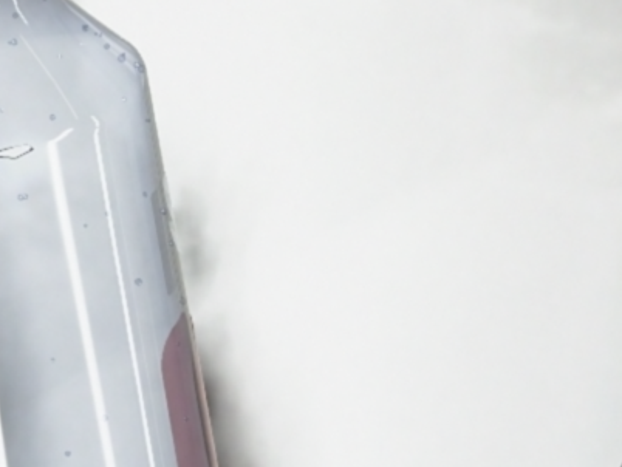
Where along the depth axis is the surface at (x=495, y=306), counting from the camera, in inches? Round it.
The range from the camera to the surface at (x=495, y=306) is 39 in.
Give me the direct distance from the surface at (x=602, y=0) to the surface at (x=616, y=101). Report lengths in inches. Round it.
Taking depth into account, the surface at (x=602, y=0) and the surface at (x=616, y=101) are 1 in apart.
depth from camera for the surface at (x=372, y=17)
Report lengths in inches. Round it.
The distance from the camera to the surface at (x=372, y=17) is 40 in.
How far is the surface at (x=616, y=101) from where the picture was taken, in inches? Round it.
Measured from the camera, the surface at (x=616, y=101) is 39 in away.
How far does the surface at (x=376, y=184) lie from the point of view of this shot, in inches? Round it.
The estimated depth of the surface at (x=376, y=184) from the camera is 39 in.
